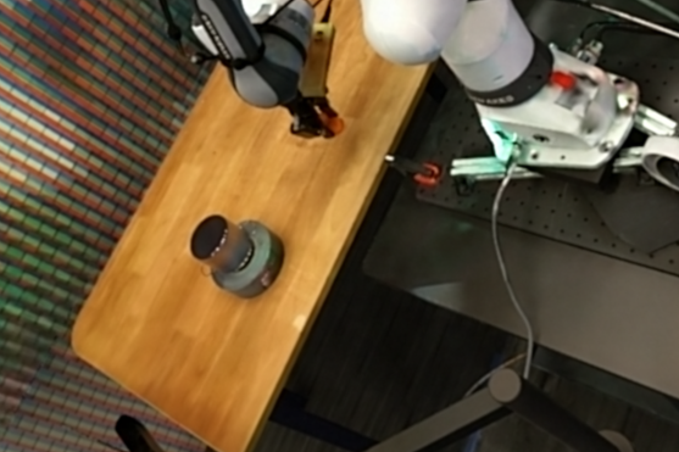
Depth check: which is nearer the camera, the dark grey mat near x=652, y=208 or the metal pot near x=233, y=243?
The dark grey mat.
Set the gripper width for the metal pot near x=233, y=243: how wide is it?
0.111 meters.
